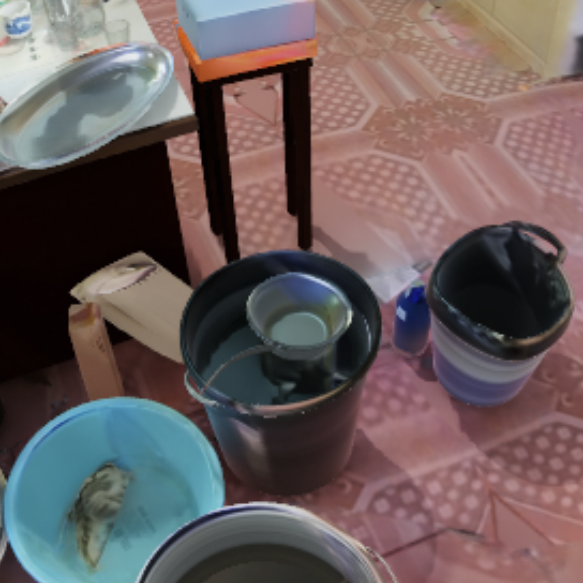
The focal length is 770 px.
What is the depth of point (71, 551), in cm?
126.4
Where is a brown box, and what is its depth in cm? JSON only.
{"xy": [108, 378], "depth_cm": 138.9}
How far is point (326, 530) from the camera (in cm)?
94.6
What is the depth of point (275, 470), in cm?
125.5
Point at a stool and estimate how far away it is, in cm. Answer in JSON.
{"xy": [299, 138], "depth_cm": 147.2}
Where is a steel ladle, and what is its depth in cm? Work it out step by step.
Location: (309, 331)
Endpoints: (255, 287), (277, 355)
Size in pixels = √((277 − 255)² + (355 − 287)²) = 71 px
True size ≈ 11.8 cm
Distance from the camera = focal length × true size ÷ size in pixels = 770 × 11.8 ÷ 71 = 128.0 cm
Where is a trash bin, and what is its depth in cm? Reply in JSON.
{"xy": [485, 333], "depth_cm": 126.1}
